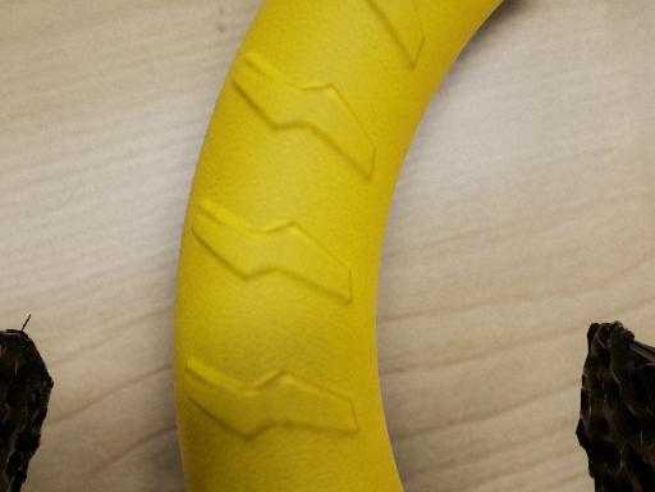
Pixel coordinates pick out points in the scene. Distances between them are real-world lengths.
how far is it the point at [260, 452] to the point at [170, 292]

55 mm.

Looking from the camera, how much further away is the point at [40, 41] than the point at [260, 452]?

47 mm.

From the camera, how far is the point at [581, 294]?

136 mm.

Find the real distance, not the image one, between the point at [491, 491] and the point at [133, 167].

115 mm.

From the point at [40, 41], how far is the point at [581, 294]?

147 mm.

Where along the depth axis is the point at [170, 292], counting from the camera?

135 mm.

